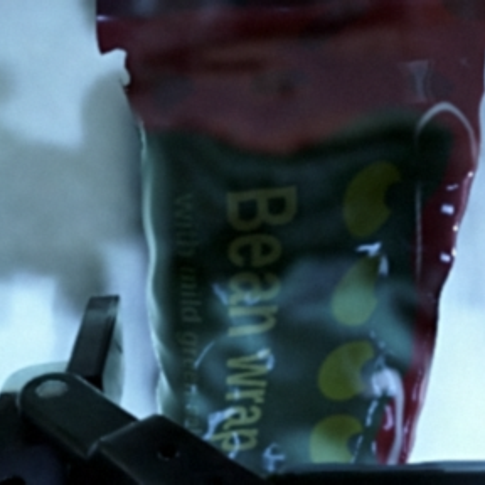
Report fingertip-to-pixel <477, 406> range.
(a) 5.0 in
(b) 3.5 in
(c) 7.1 in
(d) 2.4 in
-> (d) 2.4 in
Pixel <467, 452> is the target. How far do I shift sideways and vertically to align?
(a) right by 2.1 in, up by 1.9 in
(b) left by 2.1 in, up by 1.9 in
(c) right by 2.1 in, down by 1.9 in
(d) left by 2.1 in, down by 1.9 in
-> (c) right by 2.1 in, down by 1.9 in
Please estimate how far pixel <467, 452> lies ahead of the gripper tips along its pointing axis.
-> 0.3 in
